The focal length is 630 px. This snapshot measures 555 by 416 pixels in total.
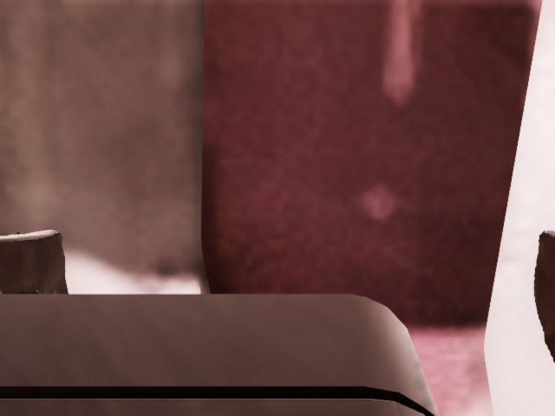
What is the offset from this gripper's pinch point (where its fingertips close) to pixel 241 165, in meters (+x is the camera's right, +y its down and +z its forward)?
(-0.011, -0.018, 0.001)

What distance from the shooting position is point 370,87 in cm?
11.0

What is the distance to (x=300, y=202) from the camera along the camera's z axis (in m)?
0.119

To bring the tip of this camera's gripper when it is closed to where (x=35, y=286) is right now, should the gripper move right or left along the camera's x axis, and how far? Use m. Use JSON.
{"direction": "left", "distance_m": 0.042}

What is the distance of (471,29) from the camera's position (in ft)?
0.349

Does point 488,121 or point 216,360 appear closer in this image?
point 216,360

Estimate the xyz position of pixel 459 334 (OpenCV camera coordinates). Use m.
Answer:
(0.037, 0.026, 0.128)

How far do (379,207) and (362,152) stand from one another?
0.037 feet

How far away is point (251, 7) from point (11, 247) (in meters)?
0.054

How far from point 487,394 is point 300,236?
0.054 meters

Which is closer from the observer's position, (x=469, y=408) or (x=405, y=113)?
(x=405, y=113)

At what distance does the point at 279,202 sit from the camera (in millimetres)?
119

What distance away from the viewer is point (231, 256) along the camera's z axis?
0.404ft

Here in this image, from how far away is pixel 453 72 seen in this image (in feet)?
0.358

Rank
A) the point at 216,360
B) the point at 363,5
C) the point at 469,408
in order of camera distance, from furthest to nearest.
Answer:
the point at 469,408 > the point at 363,5 > the point at 216,360

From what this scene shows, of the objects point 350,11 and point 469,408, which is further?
point 469,408

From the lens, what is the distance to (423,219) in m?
0.119

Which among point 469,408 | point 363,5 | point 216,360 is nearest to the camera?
point 216,360

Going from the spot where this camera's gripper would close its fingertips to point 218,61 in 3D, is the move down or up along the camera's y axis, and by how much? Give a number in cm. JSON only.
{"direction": "up", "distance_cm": 3.6}

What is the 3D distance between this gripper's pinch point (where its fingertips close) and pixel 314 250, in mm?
8

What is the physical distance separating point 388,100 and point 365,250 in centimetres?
2.9

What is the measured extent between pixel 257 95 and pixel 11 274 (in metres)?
0.050

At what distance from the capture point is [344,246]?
0.399 ft

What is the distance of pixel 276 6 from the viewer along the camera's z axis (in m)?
0.106

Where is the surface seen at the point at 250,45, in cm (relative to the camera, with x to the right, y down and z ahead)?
(-0.5, -2.8, 10.8)

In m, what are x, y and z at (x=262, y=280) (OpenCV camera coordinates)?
(-0.003, 0.014, 0.125)
